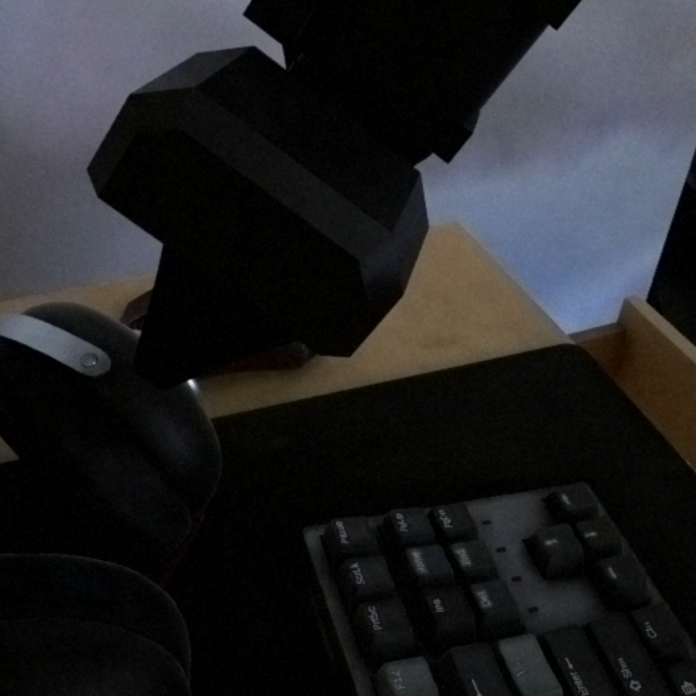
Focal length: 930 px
Question: what depth is the point at <641, 252> at
Round it.
Answer: around 124 cm

Question: From this vantage point, how far off is the point at <694, 299>? Round it.
Answer: around 189 cm

Question: what's the real distance the point at <427, 324> to the point at <135, 248>
Round it.
Answer: around 47 cm

Question: How far off is the point at <5, 654> from whoever took this picture? Round it.
Answer: around 24 cm

Question: Range to the point at <414, 289>? Round it.
Answer: around 55 cm

Question: depth of the point at <501, 99>
Round it.
Answer: around 98 cm

